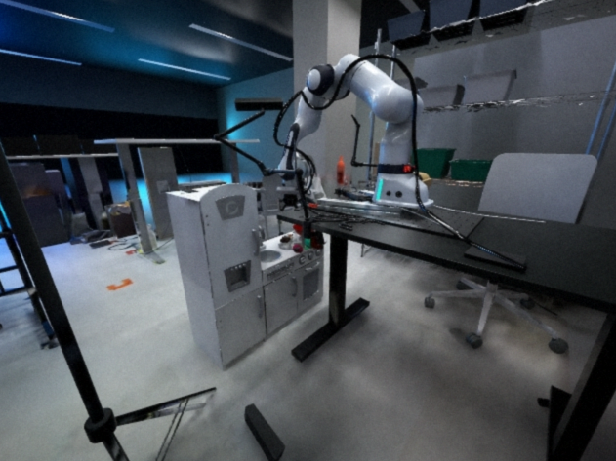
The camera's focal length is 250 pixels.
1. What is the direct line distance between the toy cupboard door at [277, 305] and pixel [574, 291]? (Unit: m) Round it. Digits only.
1.1
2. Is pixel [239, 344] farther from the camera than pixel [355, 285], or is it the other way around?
pixel [355, 285]
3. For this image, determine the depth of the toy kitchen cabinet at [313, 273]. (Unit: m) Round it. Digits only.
1.6
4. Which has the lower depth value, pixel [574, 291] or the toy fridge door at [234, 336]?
pixel [574, 291]
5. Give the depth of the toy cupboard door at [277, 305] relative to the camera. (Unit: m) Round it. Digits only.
1.4
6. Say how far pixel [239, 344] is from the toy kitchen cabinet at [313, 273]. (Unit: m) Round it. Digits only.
0.6
